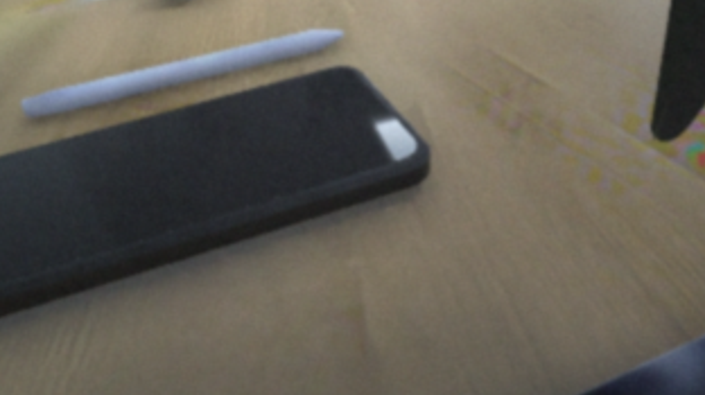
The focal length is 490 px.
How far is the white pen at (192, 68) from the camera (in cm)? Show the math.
Real span ≈ 16.2 cm
Endpoints: (23, 109), (342, 33)
Span in the image = √((342 - 23)² + (109 - 33)²) = 328 px
Distance = focal length × real span / span in the image = 490 × 16.2 / 328 = 24.2 cm
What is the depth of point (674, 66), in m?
0.079
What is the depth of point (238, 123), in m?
0.186
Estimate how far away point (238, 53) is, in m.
0.248
